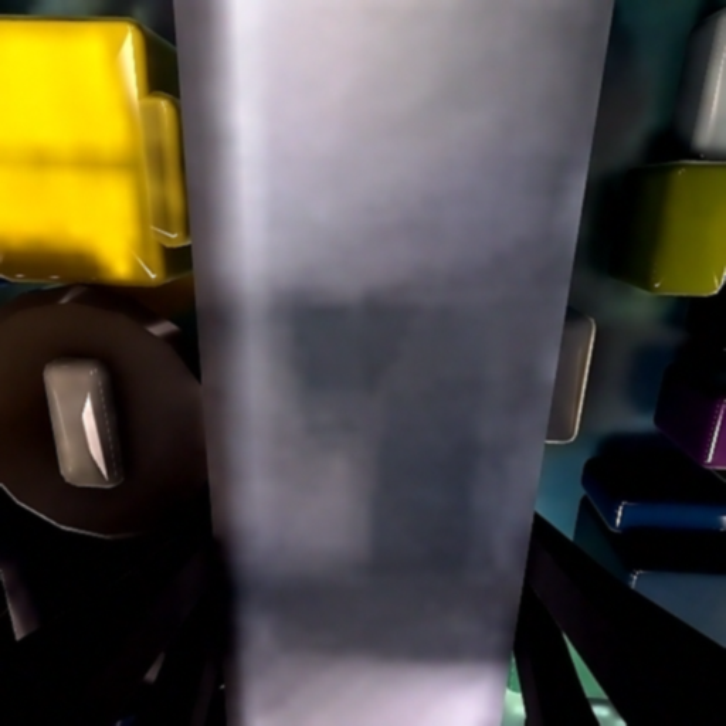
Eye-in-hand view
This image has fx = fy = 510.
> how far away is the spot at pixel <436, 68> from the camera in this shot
67 mm
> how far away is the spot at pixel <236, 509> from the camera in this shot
90 mm
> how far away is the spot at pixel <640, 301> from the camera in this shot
139 mm
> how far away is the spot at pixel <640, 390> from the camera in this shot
147 mm
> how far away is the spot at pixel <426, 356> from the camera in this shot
79 mm
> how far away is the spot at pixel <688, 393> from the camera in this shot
133 mm
